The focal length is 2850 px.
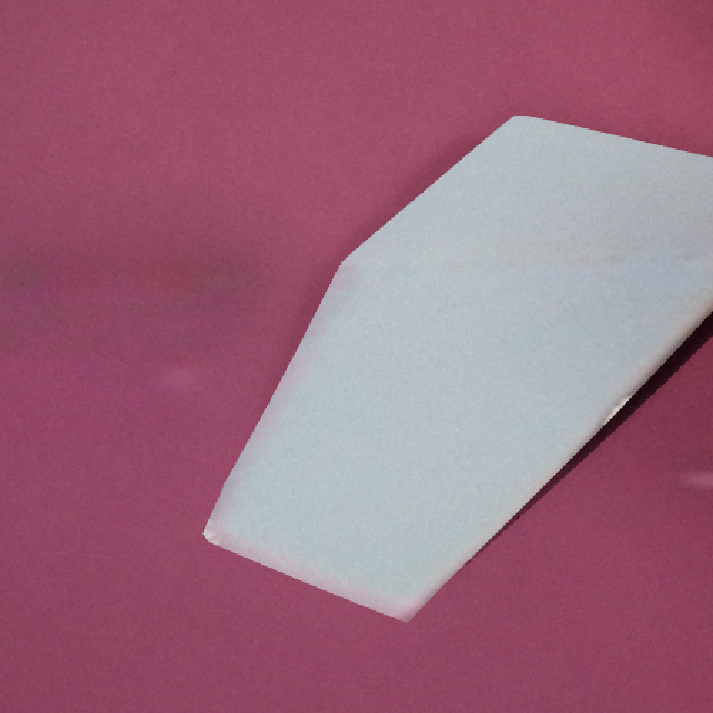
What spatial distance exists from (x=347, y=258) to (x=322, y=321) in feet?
0.046

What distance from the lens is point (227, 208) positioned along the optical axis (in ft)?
1.570

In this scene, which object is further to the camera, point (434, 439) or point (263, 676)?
point (434, 439)

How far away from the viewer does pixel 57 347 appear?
1.495 ft

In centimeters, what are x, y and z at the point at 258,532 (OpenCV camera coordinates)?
(-1.5, 2.7, 44.0)

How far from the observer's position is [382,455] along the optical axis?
1.481 feet

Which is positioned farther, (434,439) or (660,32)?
(660,32)

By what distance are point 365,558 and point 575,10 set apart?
130 millimetres

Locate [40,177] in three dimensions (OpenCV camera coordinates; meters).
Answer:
(-0.053, -0.030, 0.476)

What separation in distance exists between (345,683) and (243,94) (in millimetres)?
117

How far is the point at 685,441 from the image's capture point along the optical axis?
0.466m

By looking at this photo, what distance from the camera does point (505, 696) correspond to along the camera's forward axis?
431mm

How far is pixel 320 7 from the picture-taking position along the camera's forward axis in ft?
1.674

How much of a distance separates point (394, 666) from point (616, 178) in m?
0.105

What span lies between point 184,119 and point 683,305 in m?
0.091

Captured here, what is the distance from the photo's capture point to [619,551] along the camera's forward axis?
1.479 feet

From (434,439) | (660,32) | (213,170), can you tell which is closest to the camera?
(434,439)

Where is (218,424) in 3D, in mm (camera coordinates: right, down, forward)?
(-22, 11, 452)

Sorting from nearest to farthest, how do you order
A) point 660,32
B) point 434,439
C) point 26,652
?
point 26,652, point 434,439, point 660,32

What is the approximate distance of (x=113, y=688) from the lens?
16.55 inches

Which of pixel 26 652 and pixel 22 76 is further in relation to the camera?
pixel 22 76

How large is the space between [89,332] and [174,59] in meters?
0.063

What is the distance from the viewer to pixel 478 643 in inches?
17.16
